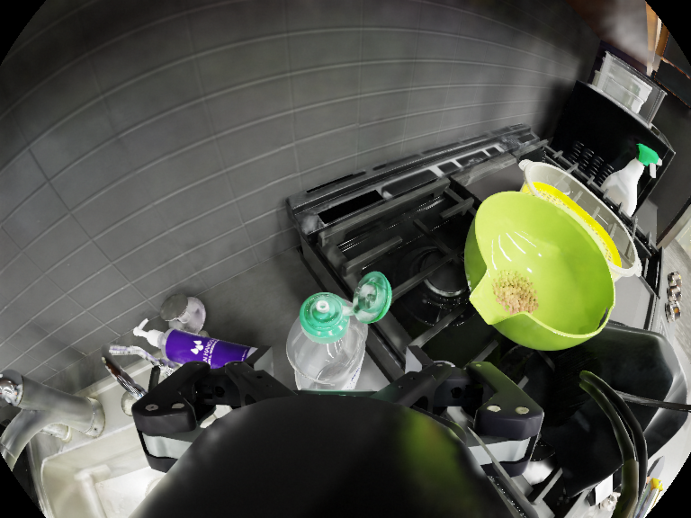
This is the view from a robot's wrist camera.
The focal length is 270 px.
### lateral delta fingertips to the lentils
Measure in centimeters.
right 21.3 centimetres

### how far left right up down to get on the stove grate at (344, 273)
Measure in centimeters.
right 0.2 centimetres / up 5.2 centimetres

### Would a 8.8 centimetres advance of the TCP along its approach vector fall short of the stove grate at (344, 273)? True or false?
true

